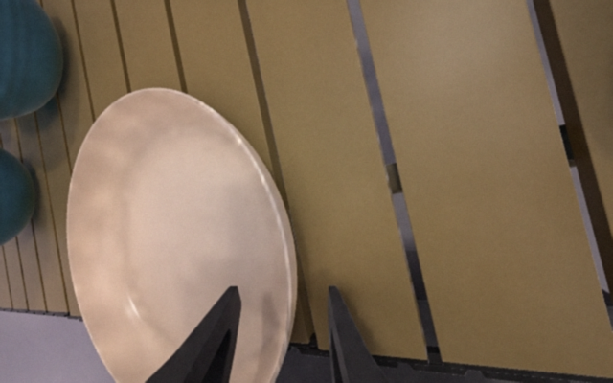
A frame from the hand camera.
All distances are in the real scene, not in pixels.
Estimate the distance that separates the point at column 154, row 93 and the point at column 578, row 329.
19.7 centimeters.
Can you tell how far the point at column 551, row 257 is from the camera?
7.8 centimeters.
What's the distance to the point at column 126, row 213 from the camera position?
18.0 centimeters.
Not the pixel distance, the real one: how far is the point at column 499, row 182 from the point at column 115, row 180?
22.8 centimeters.
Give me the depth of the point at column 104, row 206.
17.6 centimeters.
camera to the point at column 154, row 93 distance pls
12.0 centimeters.
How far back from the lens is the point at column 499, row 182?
8.3 centimeters.
